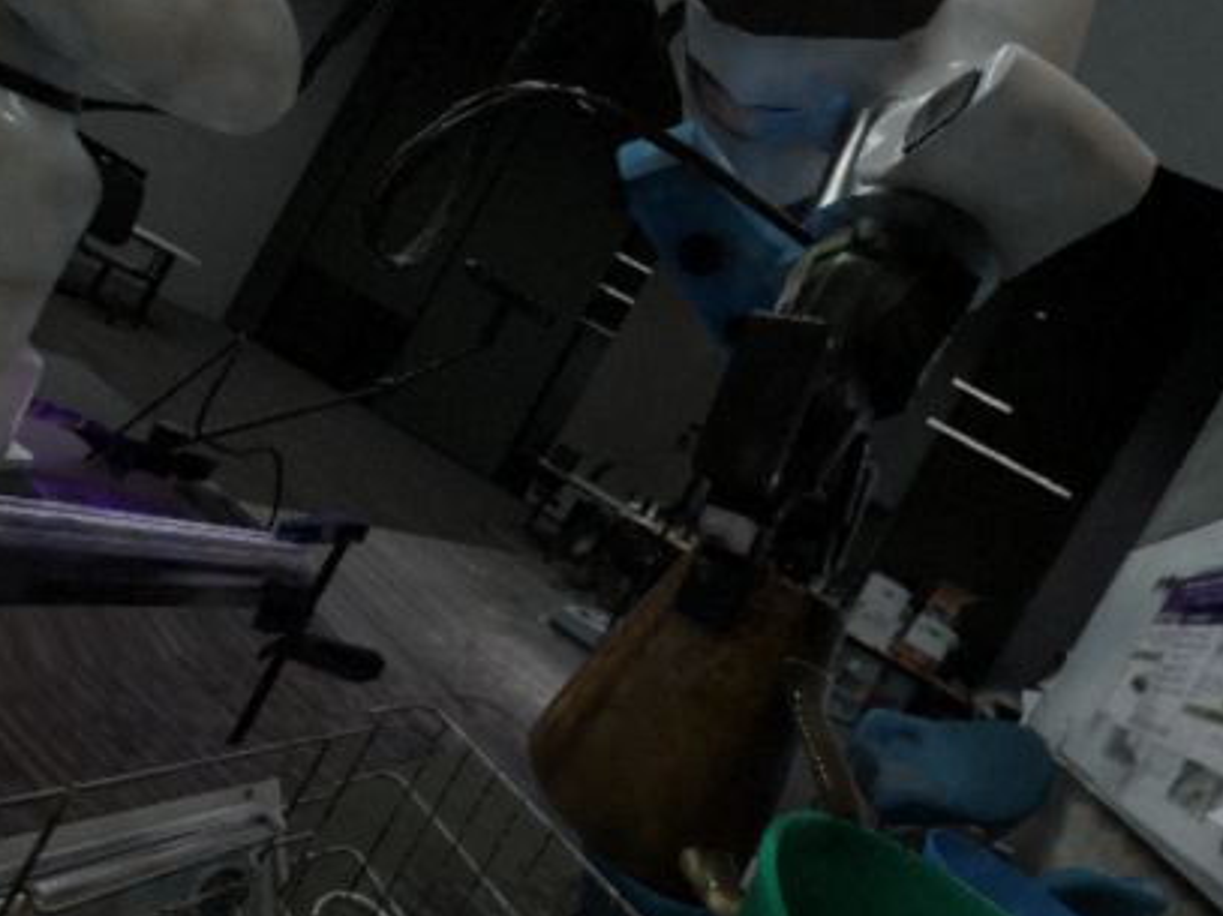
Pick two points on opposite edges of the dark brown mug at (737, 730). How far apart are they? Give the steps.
Actual size ~ 11.3 cm
Opposite edges: (612, 864), (846, 615)
Size in pixels = sqrt((846 - 612)**2 + (864 - 615)**2) = 342 px
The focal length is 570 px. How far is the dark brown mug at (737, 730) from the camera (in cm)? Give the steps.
Distance from the camera = focal length * actual size / size in pixels = 570 * 11.3 / 342 = 18.8 cm
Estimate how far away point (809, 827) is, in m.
0.11
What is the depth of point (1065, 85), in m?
0.17
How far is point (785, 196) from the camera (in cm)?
32.7
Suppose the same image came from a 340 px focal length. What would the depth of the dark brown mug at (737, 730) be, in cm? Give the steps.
Distance from the camera = focal length * actual size / size in pixels = 340 * 11.3 / 342 = 11.2 cm
